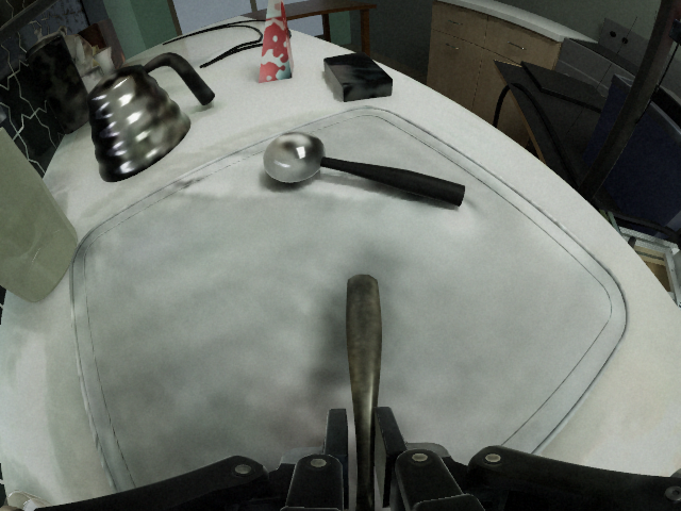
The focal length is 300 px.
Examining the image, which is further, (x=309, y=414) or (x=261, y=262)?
(x=261, y=262)

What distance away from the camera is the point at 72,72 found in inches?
15.12

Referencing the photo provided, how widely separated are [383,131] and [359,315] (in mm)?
231

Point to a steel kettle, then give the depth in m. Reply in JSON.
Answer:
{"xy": [128, 103], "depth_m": 0.257}

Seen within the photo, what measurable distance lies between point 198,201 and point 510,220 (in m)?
0.273

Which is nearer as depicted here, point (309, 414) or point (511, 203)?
point (309, 414)

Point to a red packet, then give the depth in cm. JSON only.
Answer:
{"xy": [281, 63], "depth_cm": 38.8}

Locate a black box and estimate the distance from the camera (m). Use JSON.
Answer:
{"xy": [356, 76], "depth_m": 0.344}

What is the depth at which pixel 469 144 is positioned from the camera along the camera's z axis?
285 millimetres

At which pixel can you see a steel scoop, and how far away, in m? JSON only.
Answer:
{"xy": [301, 154], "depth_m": 0.227}

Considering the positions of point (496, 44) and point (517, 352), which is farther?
point (496, 44)

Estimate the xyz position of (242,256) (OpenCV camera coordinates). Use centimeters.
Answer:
(-7.3, 0.0, 21.4)

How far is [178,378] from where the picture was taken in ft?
0.532

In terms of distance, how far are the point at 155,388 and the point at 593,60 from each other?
5.358ft

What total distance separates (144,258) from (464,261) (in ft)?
0.842

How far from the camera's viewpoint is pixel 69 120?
435 mm

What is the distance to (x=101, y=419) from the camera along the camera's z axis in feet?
0.464

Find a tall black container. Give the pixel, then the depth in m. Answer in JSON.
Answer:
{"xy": [57, 88], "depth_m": 0.368}

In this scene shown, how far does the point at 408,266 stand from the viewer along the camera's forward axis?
20.0cm

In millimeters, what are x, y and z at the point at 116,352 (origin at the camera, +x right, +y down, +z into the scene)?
(-166, 72, 172)

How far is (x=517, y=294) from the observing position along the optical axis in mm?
181

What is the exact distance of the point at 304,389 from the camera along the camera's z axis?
158 mm
